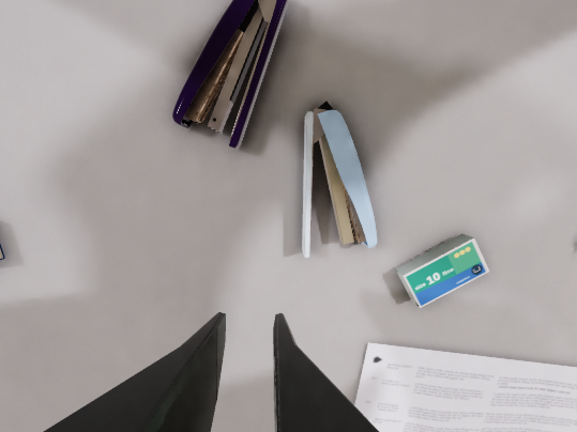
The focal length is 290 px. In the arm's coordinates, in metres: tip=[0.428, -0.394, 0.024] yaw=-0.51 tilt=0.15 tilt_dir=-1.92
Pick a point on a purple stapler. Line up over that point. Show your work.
Purple stapler: pixel (249, 8)
Going straight down, the gripper lands at: (263, 264)
Offset right in the image ≈ -0.004 m
Offset up in the image ≈ 0.153 m
Image right, in the arm's axes = (cos(yaw), sin(yaw)) = (cos(-0.51), sin(-0.51)) = (0.873, -0.488)
Image up, in the arm's axes = (-sin(yaw), cos(yaw)) = (0.488, 0.873)
Move = offset right · image right + offset up · image up = -0.004 · (0.873, -0.488) + 0.153 · (0.488, 0.873) = (0.071, 0.136) m
Target = tip + move = (0.428, -0.394) + (0.071, 0.136) = (0.499, -0.258) m
Distance to move = √(0.071² + 0.136²) = 0.153 m
Already lined up (within 0.02 m)? 0.153 ≥ 0.02, so no
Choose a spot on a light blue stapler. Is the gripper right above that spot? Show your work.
Light blue stapler: pixel (322, 121)
Going straight down, the gripper lands at: (263, 264)
Offset right in the image ≈ 0.036 m
Offset up in the image ≈ 0.095 m
Image right, in the arm's axes = (cos(yaw), sin(yaw)) = (cos(-0.51), sin(-0.51)) = (0.873, -0.488)
Image up, in the arm's axes = (-sin(yaw), cos(yaw)) = (0.488, 0.873)
Move = offset right · image right + offset up · image up = 0.036 · (0.873, -0.488) + 0.095 · (0.488, 0.873) = (0.078, 0.065) m
Target = tip + move = (0.428, -0.394) + (0.078, 0.065) = (0.506, -0.329) m
Distance to move = √(0.078² + 0.065²) = 0.102 m
Lined up (within 0.02 m)? 0.102 ≥ 0.02, so no
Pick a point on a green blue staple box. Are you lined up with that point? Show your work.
Green blue staple box: pixel (443, 275)
Going straight down, the gripper lands at: (263, 264)
Offset right in the image ≈ 0.122 m
Offset up in the image ≈ -0.004 m
Image right, in the arm's axes = (cos(yaw), sin(yaw)) = (cos(-0.51), sin(-0.51)) = (0.873, -0.488)
Image up, in the arm's axes = (-sin(yaw), cos(yaw)) = (0.488, 0.873)
Move = offset right · image right + offset up · image up = 0.122 · (0.873, -0.488) + (-0.004) · (0.488, 0.873) = (0.105, -0.063) m
Target = tip + move = (0.428, -0.394) + (0.105, -0.063) = (0.533, -0.457) m
Distance to move = √(0.105² + (-0.063)²) = 0.122 m
Lined up (within 0.02 m)? 0.122 ≥ 0.02, so no
